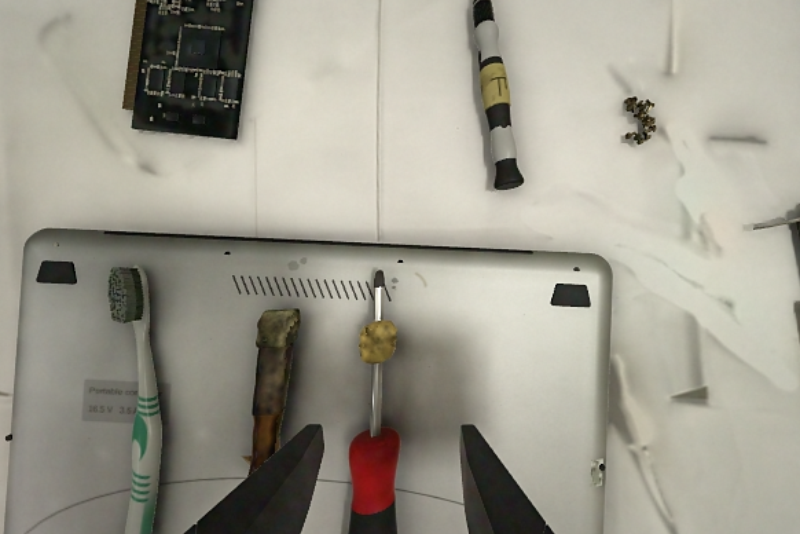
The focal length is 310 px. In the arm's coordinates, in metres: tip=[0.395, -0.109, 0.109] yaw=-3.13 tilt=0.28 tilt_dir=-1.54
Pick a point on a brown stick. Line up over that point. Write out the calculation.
Brown stick: at (275, 370)
Going straight down, the gripper lands at: (407, 365)
Gap right in the picture ~ -0.065 m
Gap up in the picture ~ 0.001 m
Picture right, in the arm's axes = (cos(yaw), sin(yaw)) = (cos(-3.13), sin(-3.13)) = (-1.000, -0.012)
Picture up, in the arm's axes = (-sin(yaw), cos(yaw)) = (0.012, -1.000)
Move = gap right * picture right + gap up * picture up = -0.065 * (-1.000, -0.012) + 0.001 * (0.012, -1.000) = (0.065, 0.000) m
New position = tip + move = (0.395, -0.109) + (0.065, 0.000) = (0.460, -0.109) m
Length of the move = sqrt(0.065**2 + 0.000**2) = 0.065 m
Lined up already (within 0.02 m)? 0.065 >= 0.02, so no
